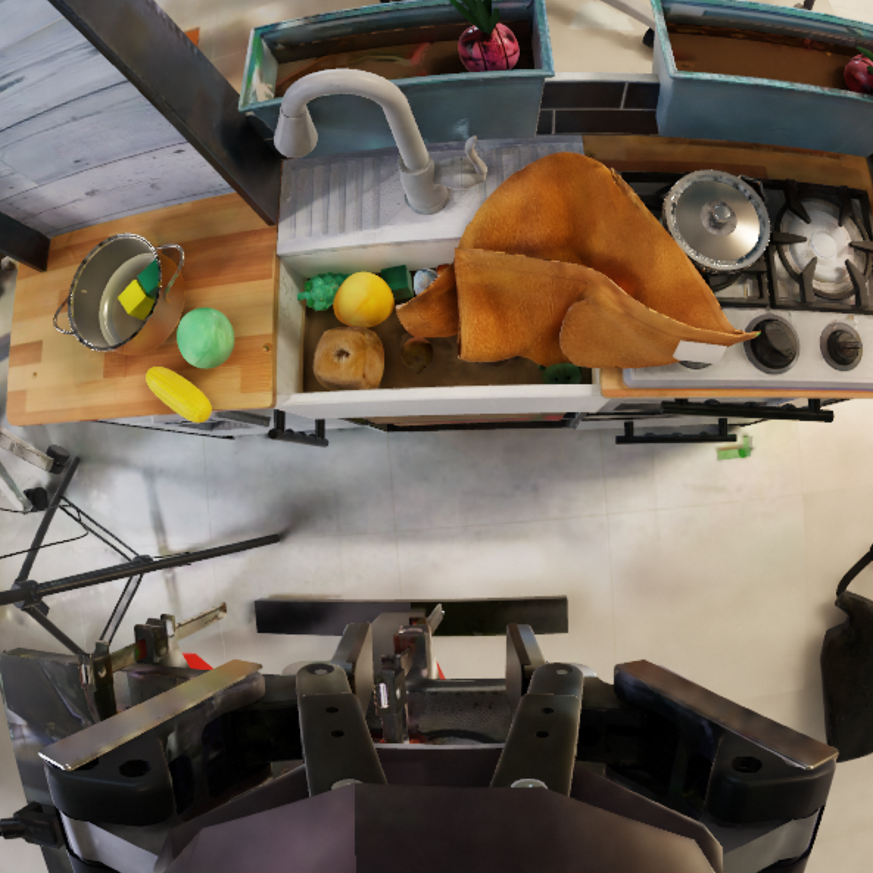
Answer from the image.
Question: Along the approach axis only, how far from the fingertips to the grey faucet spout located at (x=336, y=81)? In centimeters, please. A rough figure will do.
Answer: 22

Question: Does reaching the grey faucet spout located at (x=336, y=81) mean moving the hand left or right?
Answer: left

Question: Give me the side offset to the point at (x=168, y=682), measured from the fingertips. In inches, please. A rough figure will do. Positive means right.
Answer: -9

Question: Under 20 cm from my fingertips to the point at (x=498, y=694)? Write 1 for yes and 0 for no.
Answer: 0

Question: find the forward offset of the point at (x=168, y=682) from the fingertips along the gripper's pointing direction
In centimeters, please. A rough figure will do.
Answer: 29

